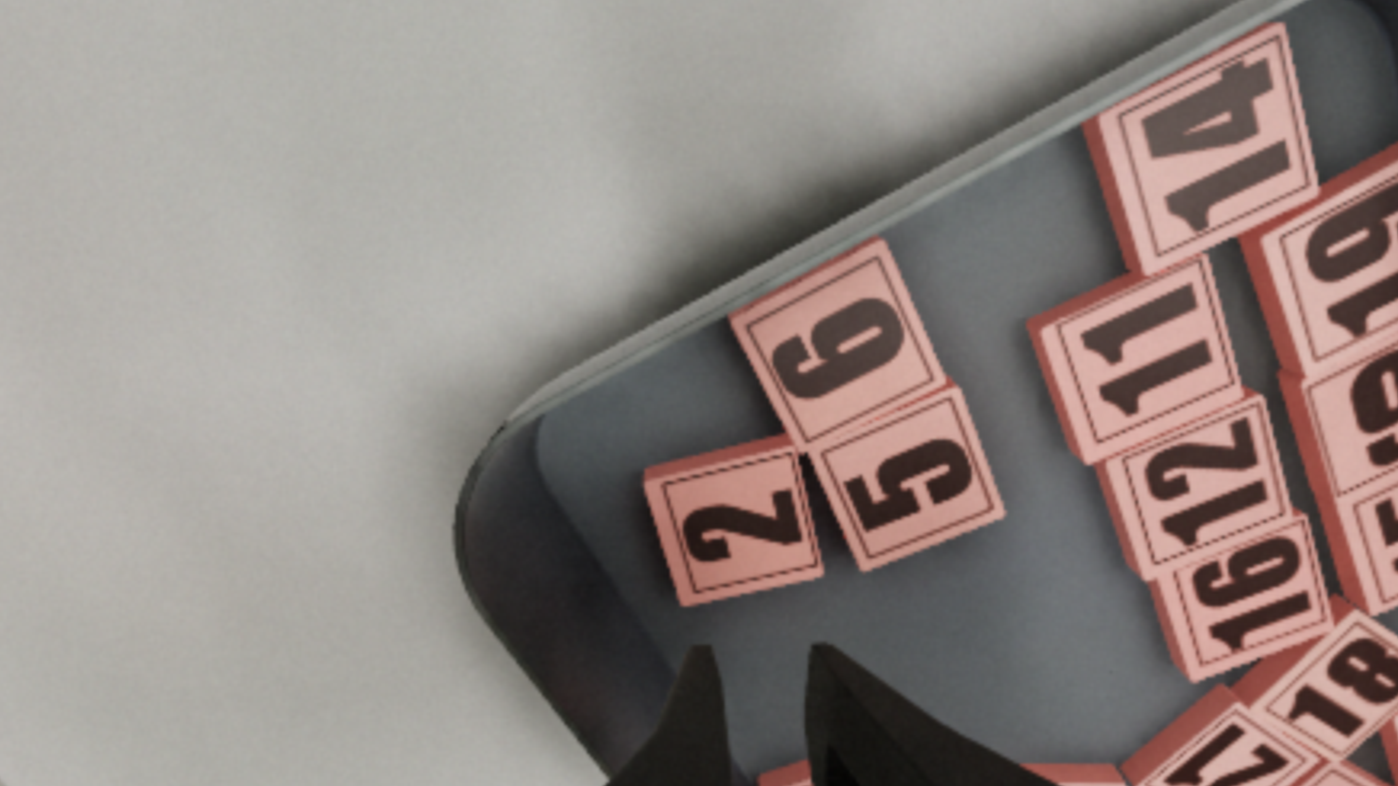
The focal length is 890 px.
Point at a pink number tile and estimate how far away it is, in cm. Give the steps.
Location: (748, 498)
Edges: (660, 540), (807, 503)
Size in the image = √((807 - 660)² + (540 - 503)²) = 152 px
Physical size ≈ 3.0 cm
Distance from the camera = focal length × physical size / size in the image = 890 × 3.0 / 152 = 17.6 cm
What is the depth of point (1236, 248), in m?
0.160
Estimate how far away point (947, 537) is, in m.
0.177
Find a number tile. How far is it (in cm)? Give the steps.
Location: (905, 508)
Edges: (834, 509), (980, 444)
Size in the image = √((980 - 834)² + (509 - 444)²) = 160 px
Physical size ≈ 3.0 cm
Distance from the camera = focal length × physical size / size in the image = 890 × 3.0 / 160 = 16.7 cm
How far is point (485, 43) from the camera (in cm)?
15.1
